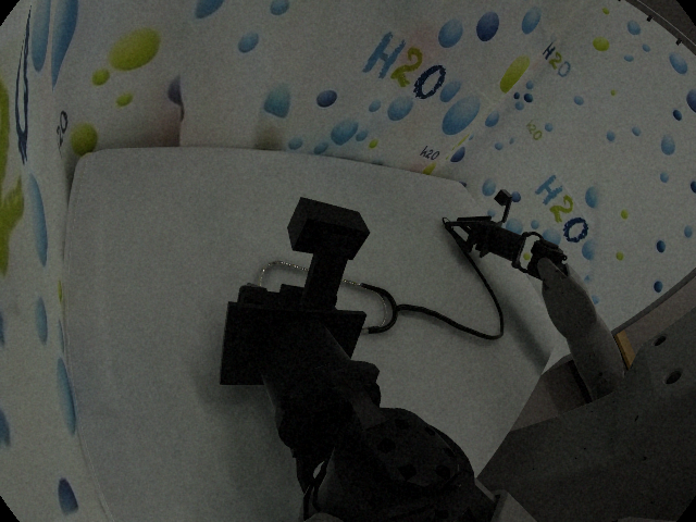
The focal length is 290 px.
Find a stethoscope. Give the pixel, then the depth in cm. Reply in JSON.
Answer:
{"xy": [375, 330], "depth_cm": 34.2}

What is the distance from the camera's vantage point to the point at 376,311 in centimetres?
37.3

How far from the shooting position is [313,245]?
0.169 meters

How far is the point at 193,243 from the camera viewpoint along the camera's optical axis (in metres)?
0.290

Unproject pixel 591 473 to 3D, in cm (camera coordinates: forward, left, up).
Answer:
(21.7, -33.4, -29.2)

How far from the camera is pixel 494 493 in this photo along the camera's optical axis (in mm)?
105

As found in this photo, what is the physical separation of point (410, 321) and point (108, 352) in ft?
1.195

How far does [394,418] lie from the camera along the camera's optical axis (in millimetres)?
103

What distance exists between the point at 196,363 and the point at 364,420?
0.191 meters

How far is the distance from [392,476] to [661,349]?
467 millimetres

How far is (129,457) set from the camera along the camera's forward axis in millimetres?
144

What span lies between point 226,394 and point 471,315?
419 mm

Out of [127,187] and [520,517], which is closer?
[520,517]

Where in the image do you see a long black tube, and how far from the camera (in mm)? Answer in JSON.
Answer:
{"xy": [499, 335], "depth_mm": 464}

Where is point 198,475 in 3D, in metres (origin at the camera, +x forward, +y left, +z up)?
(0.166, 0.121, -0.173)

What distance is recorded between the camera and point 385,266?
435 millimetres

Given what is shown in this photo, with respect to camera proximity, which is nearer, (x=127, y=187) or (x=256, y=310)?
(x=256, y=310)

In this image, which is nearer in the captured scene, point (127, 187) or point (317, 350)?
point (317, 350)

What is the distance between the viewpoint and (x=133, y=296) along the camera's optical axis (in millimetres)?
221
